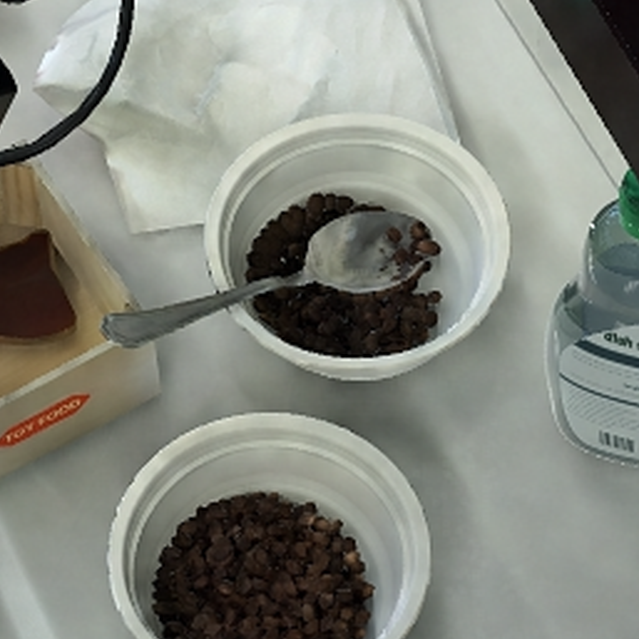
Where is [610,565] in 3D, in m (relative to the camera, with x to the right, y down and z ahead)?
(0.145, 0.122, 1.836)

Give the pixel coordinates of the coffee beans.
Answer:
[277, 515]

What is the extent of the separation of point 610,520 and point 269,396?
18.6 centimetres

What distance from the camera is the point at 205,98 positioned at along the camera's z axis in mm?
1964

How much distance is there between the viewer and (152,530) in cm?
181.5

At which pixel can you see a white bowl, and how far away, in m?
(418, 182), 1.923 m

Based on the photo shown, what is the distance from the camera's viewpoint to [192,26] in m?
2.00

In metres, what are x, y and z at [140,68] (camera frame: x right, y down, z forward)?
(-0.094, -0.132, 1.946)

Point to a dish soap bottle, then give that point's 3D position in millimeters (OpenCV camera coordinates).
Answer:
(627, 314), at (145, -2, 1741)

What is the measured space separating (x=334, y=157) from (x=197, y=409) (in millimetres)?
152

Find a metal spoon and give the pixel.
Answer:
(346, 237)

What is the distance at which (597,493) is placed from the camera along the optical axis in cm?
185.8

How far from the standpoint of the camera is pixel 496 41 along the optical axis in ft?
6.58

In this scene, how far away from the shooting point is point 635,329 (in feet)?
5.74

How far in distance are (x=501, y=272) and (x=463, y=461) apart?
0.10 m

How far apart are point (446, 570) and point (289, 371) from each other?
139 mm

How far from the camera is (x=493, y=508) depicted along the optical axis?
1854 mm

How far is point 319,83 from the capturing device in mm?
1975
